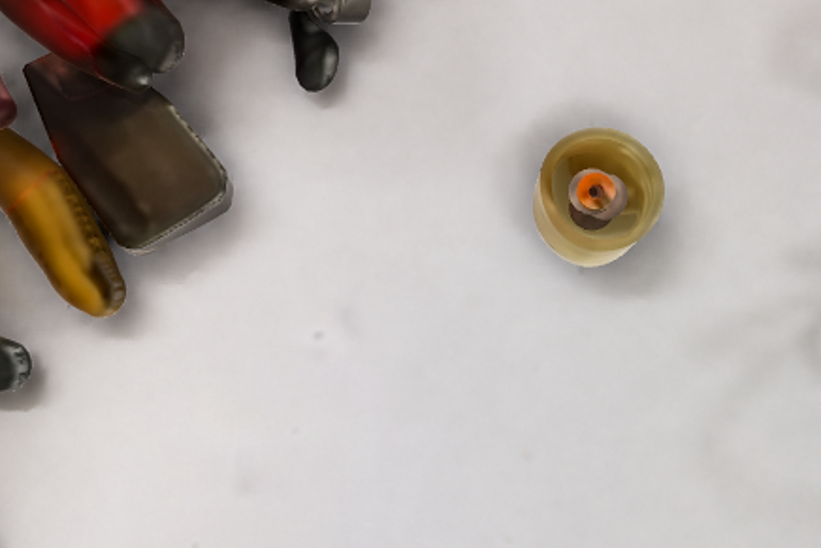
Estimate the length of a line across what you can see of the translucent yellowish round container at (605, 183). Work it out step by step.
Actual span ≈ 3.4 cm
Edge pixels: (546, 243), (643, 146)
Apparent span = sqrt((643 - 546)^2 + (243 - 146)^2) = 137 px
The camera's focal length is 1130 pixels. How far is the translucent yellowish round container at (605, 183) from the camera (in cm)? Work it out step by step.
Distance from the camera = focal length * actual span / apparent span = 1130 * 3.4 / 137 = 28.0 cm
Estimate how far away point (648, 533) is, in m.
0.281
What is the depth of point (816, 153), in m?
0.293
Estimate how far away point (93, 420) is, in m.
0.279
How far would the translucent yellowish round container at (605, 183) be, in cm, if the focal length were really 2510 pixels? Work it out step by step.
Distance from the camera = focal length * actual span / apparent span = 2510 * 3.4 / 137 = 62.3 cm
